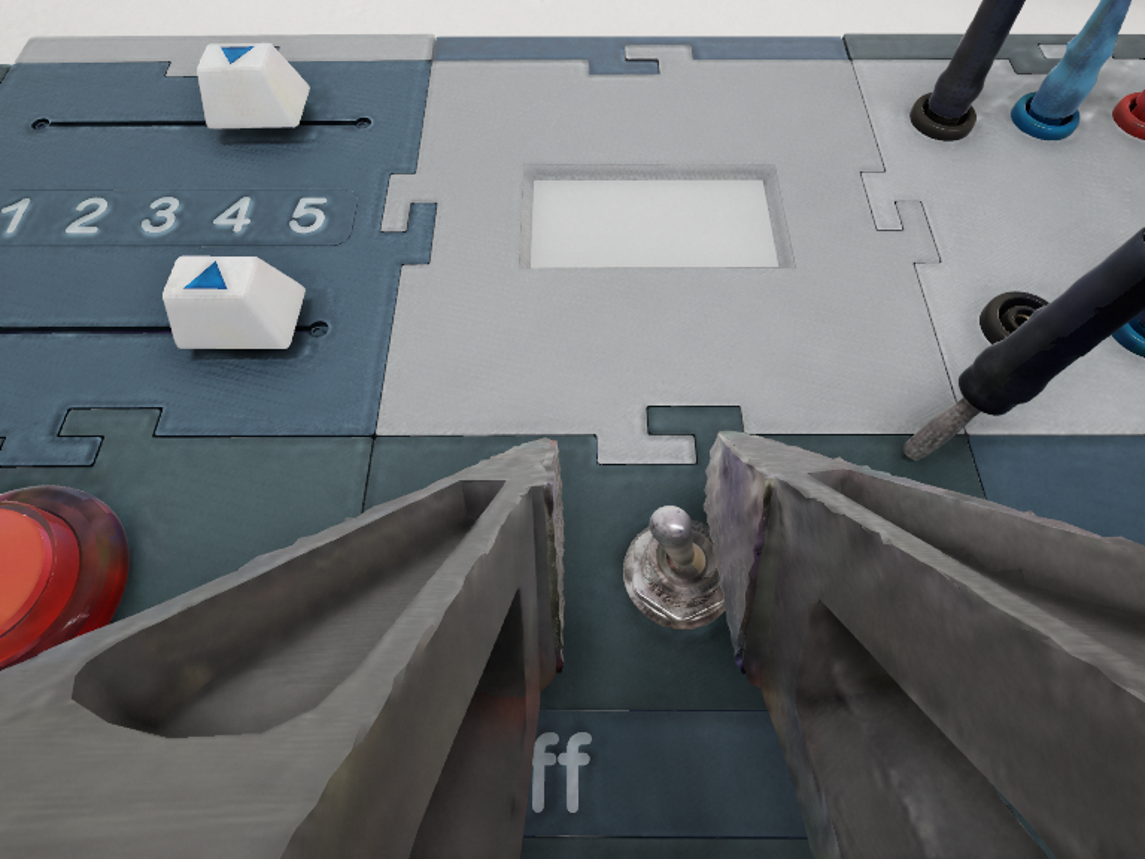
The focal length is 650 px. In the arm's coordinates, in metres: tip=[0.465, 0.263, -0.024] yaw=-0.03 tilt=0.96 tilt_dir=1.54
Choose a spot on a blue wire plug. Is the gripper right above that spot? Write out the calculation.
Blue wire plug: at (1075, 88)
Going straight down, the gripper lands at: (623, 536)
Gap right in the picture ~ 0.096 m
Gap up in the picture ~ 0.093 m
Picture right, in the arm's axes = (cos(yaw), sin(yaw)) = (cos(-0.03), sin(-0.03)) = (1.000, -0.030)
Picture up, in the arm's axes = (-sin(yaw), cos(yaw)) = (0.030, 1.000)
Move = gap right * picture right + gap up * picture up = 0.096 * (1.000, -0.030) + 0.093 * (0.030, 1.000) = (0.099, 0.090) m
New position = tip + move = (0.465, 0.263) + (0.099, 0.090) = (0.564, 0.353) m
Distance to move = sqrt(0.099**2 + 0.090**2) = 0.134 m
Lined up (within 0.02 m)? 0.134 >= 0.02, so no
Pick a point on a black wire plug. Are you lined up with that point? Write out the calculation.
Black wire plug: at (1086, 301)
Going straight down, the gripper lands at: (623, 536)
Gap right in the picture ~ 0.053 m
Gap up in the picture ~ 0.018 m
Picture right, in the arm's axes = (cos(yaw), sin(yaw)) = (cos(-0.03), sin(-0.03)) = (1.000, -0.030)
Picture up, in the arm's axes = (-sin(yaw), cos(yaw)) = (0.030, 1.000)
Move = gap right * picture right + gap up * picture up = 0.053 * (1.000, -0.030) + 0.018 * (0.030, 1.000) = (0.054, 0.016) m
New position = tip + move = (0.465, 0.263) + (0.054, 0.016) = (0.519, 0.279) m
Distance to move = sqrt(0.054**2 + 0.016**2) = 0.056 m
Lined up (within 0.02 m)? 0.056 >= 0.02, so no
